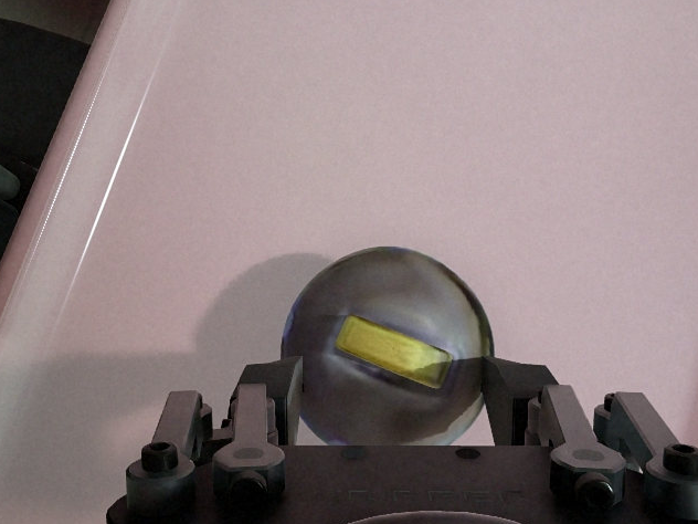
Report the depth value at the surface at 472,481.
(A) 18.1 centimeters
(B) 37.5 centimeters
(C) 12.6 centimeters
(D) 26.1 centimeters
C
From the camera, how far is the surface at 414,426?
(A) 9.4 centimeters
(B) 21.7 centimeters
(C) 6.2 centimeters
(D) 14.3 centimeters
B
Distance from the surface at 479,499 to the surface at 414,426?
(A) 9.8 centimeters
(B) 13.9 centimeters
A
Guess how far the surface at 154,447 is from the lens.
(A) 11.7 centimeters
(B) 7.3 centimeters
A
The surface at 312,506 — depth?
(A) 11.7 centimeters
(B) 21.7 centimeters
A
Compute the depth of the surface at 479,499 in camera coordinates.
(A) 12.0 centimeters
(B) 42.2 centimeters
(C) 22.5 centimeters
A
